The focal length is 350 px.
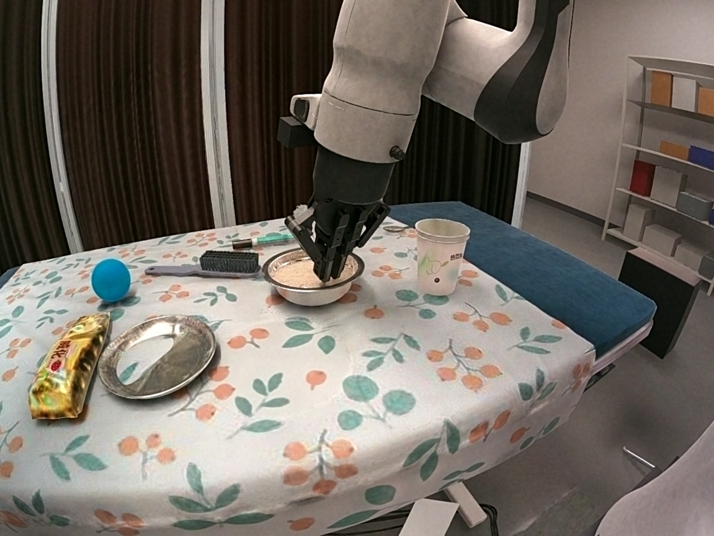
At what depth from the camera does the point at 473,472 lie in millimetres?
322

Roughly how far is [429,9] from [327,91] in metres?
0.107

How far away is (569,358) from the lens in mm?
324

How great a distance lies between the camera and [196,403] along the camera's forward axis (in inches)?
10.82

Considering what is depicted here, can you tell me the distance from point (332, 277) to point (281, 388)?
0.165 metres

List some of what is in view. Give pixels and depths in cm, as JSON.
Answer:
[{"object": "brush", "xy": [237, 267], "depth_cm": 49.2}, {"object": "paper cup", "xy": [459, 233], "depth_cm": 45.8}, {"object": "steel bowl", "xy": [289, 293], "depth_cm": 41.5}, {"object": "steel plate", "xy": [199, 341], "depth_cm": 35.5}, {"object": "blue ball", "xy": [106, 282], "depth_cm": 39.2}, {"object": "gold snack package", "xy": [85, 335], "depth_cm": 30.4}]

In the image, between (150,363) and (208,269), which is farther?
(208,269)

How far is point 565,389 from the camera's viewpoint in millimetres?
323

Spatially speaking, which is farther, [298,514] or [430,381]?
[430,381]

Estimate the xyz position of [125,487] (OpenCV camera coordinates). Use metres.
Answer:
(-0.174, 0.165, 0.184)

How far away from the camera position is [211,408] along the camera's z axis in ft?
0.890

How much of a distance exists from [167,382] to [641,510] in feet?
1.297

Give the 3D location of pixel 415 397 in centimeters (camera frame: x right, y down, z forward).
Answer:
(5.2, 11.4, 29.2)

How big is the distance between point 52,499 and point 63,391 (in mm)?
102

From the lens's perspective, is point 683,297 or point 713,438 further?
point 683,297

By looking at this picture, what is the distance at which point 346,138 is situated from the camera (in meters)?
0.271

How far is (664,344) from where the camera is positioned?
122.5 cm

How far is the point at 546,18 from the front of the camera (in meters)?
0.185
